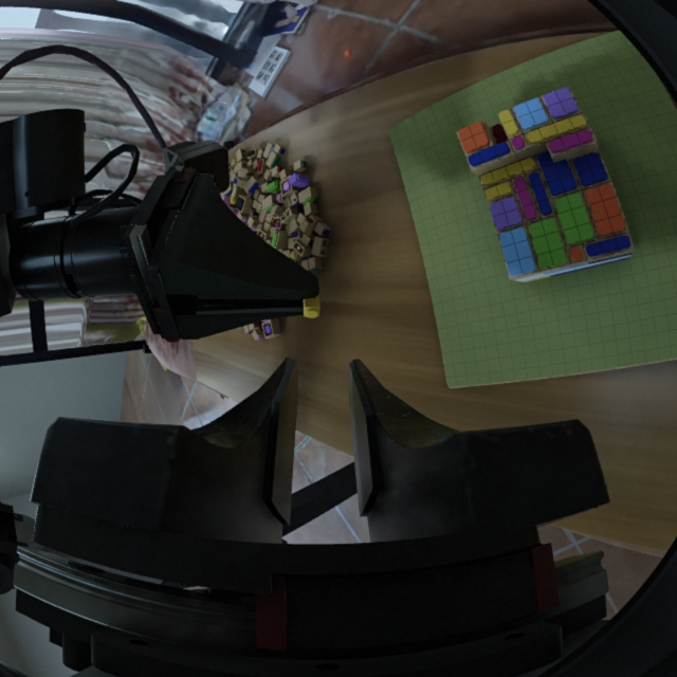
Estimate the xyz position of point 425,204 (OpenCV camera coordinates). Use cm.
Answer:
(5.9, -9.0, 21.8)

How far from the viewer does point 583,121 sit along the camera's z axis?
10.4 cm

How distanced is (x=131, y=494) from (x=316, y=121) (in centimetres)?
33.3

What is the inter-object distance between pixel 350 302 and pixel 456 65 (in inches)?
8.02

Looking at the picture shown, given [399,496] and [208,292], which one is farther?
[208,292]

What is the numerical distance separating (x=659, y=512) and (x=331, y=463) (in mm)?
952

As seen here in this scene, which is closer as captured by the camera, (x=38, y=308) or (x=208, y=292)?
(x=208, y=292)

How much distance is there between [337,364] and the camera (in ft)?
0.97

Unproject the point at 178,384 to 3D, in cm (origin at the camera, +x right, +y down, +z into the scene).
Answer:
(-89.8, 25.8, 180.4)

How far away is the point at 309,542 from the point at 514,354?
1233mm

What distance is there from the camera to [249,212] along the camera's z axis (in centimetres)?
34.9

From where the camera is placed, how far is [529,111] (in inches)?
4.69

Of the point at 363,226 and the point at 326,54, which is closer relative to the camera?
the point at 363,226

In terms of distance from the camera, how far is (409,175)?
0.22m

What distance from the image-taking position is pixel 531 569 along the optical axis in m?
0.03

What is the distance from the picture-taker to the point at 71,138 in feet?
0.47

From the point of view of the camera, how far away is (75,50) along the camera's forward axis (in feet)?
0.40
